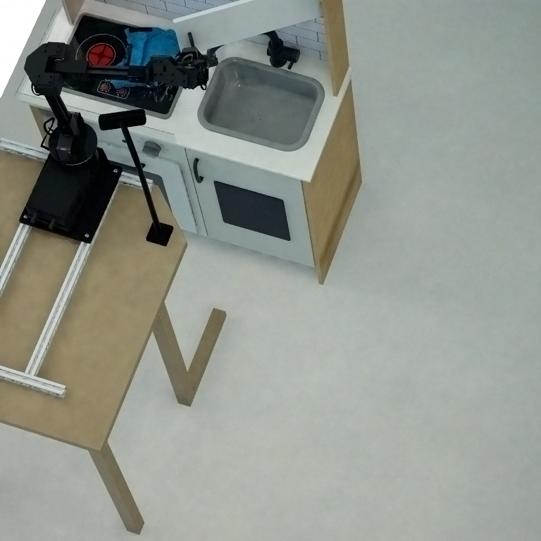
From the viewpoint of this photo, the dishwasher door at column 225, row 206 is 4.5m away.
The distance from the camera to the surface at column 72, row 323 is 4.1m.
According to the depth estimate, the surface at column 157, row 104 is 4.4m from the camera.
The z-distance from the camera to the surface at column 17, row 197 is 4.3m.
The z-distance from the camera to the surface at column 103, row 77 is 3.9m.
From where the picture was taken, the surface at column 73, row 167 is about 4.2m away.
